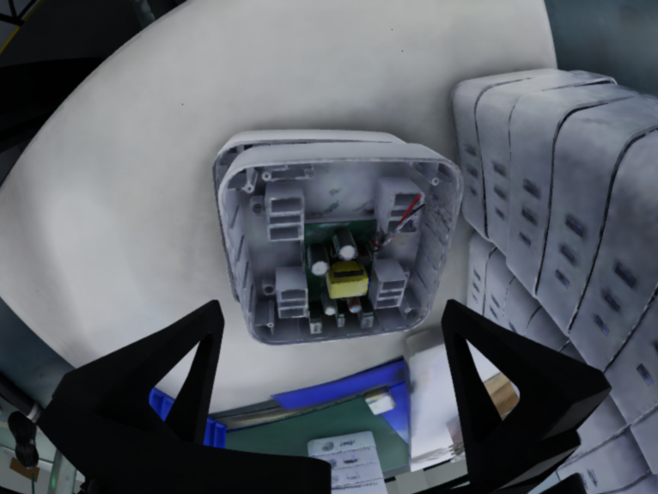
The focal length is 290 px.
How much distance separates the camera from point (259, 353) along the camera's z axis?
0.220m

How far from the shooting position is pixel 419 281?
15.2cm

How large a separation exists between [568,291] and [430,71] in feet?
0.391

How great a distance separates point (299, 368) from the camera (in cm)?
23.9

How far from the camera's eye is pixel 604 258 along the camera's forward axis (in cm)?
6.1

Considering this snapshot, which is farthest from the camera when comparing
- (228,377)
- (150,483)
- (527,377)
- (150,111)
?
(228,377)

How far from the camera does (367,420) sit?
1.070 feet

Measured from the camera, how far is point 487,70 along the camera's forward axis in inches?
4.85

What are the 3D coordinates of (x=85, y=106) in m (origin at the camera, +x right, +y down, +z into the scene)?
(-0.126, -0.073, 0.101)

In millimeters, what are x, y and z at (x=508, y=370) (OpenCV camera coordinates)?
(54, 37, 70)

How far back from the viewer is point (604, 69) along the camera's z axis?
0.121 metres

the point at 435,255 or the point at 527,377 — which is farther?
the point at 435,255

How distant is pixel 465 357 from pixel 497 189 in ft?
0.257

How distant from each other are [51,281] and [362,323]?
0.763 ft

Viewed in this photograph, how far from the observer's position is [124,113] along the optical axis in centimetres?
11.0

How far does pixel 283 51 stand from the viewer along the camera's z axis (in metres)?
0.110

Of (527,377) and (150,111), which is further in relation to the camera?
(150,111)

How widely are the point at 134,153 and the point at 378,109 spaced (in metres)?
0.127

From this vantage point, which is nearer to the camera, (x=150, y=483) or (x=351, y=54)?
(x=150, y=483)

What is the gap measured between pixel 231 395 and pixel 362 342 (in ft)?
0.478

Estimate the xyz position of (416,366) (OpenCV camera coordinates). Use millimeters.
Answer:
(75, 102, 228)

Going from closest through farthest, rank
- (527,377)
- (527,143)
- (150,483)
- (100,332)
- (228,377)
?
(150,483) → (527,377) → (527,143) → (100,332) → (228,377)

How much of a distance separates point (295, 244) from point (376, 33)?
109 millimetres
